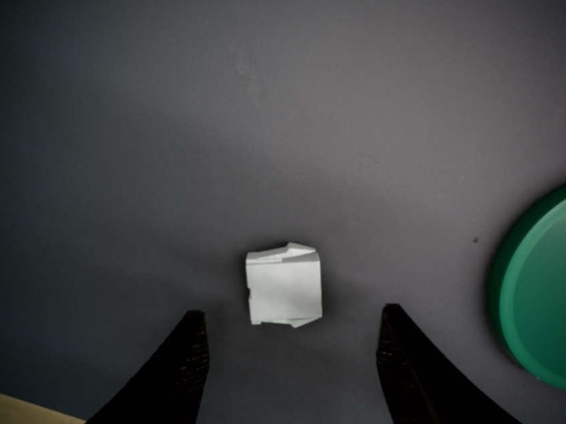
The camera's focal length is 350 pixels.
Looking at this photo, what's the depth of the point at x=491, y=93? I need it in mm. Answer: Its depth is about 119 millimetres.
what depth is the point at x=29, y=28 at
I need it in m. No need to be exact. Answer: Somewhere near 0.12 metres.
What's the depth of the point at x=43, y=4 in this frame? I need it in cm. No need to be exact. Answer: The depth is 11 centimetres.
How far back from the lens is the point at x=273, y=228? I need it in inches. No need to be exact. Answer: The camera is 5 inches from the point at x=273, y=228.
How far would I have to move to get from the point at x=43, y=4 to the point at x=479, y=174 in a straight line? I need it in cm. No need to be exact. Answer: Estimated: 16 centimetres.
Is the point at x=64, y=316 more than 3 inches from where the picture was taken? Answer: Yes
